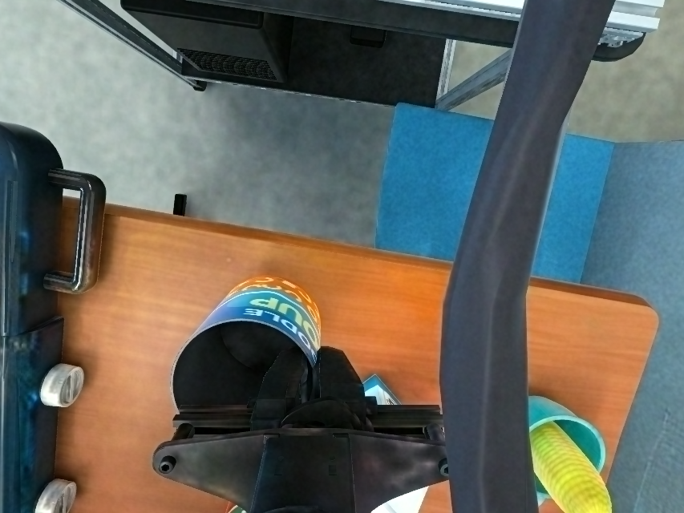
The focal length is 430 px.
Q: What's the depth of the spot at pixel 216,416 in this frame?
A: 304 millimetres B: 157 millimetres C: 589 millimetres
A: B
Q: Give me the range from the camera to the spot at pixel 305,470.
A: 123 millimetres B: 87 millimetres
A: A
Q: Which one is deeper in the image, the spot at pixel 157,502 or the spot at pixel 87,199?
A: the spot at pixel 87,199 B: the spot at pixel 157,502
A: B
Q: Q: distance between the spot at pixel 157,502 and the spot at pixel 216,416?
A: 516 millimetres B: 236 millimetres
A: B
Q: Distance of the spot at pixel 257,409 relative to the spot at pixel 87,199?
A: 192 millimetres B: 127 millimetres
A: A
Q: I'm trying to tell which is farther from the camera, the spot at pixel 633,14 or the spot at pixel 257,409.
A: the spot at pixel 257,409 B: the spot at pixel 633,14
A: B
Q: Give me the depth of the spot at pixel 446,114.
A: 271 millimetres B: 469 millimetres
A: B
